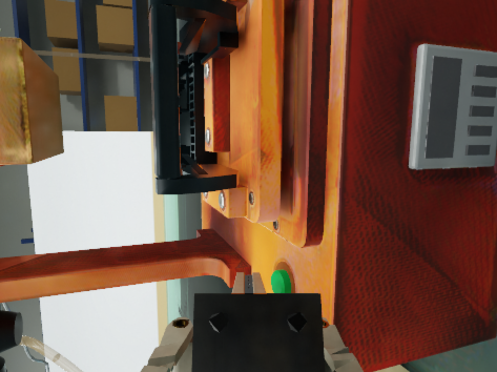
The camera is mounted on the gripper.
tool tip to pixel (492, 353), in tool frame -> right 15.0 cm, down 4.6 cm, forward 1.2 cm
What left-right shift would put the TCP in line with pixel (150, 261)? -> left 7.3 cm
How far ahead, along the approach direction, is pixel (150, 261) from the gripper fingers? -> around 6.9 cm
